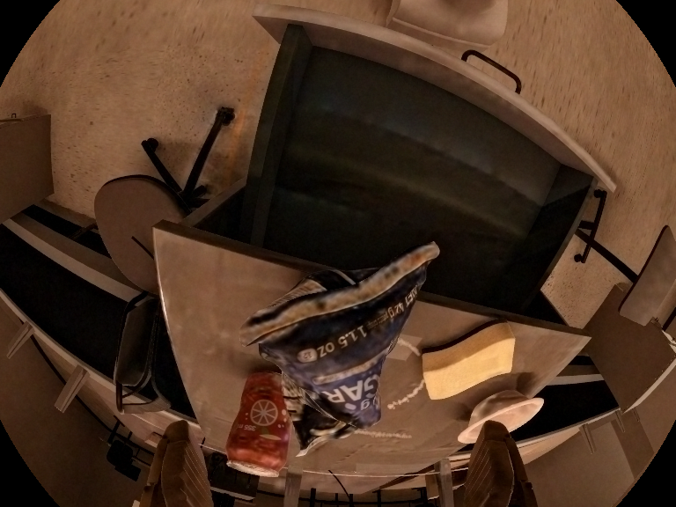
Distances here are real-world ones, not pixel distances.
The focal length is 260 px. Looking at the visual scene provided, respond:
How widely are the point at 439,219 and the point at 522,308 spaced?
242 millimetres

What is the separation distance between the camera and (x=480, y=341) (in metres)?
0.223

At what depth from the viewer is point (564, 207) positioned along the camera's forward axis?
33.5 centimetres

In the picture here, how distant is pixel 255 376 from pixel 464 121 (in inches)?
18.24

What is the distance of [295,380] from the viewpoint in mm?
135

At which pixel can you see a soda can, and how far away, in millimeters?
[265, 413], 226 millimeters

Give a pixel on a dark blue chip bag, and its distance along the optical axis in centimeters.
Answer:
[342,325], 14.4 centimeters

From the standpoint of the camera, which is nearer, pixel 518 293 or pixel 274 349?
pixel 274 349

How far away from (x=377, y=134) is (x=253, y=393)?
383mm

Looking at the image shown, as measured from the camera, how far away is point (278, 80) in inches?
9.80

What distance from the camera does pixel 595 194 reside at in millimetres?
924

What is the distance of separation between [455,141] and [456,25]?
568 mm

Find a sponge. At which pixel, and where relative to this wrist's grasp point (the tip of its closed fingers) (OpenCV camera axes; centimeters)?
[461, 368], offset (12.9, 3.2, 12.7)

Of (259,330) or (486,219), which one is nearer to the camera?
(259,330)

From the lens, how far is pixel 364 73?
31.5 cm

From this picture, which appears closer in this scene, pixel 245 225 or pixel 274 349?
pixel 274 349

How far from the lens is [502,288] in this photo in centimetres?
47.0

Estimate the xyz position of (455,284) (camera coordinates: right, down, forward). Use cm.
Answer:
(23.9, 6.4, 48.9)

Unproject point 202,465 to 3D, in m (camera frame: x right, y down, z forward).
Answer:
(-0.061, 0.095, 0.077)

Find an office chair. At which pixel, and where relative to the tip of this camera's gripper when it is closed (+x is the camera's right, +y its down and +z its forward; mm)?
(147, 203), offset (-581, -239, 530)

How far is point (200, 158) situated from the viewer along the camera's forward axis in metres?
0.864
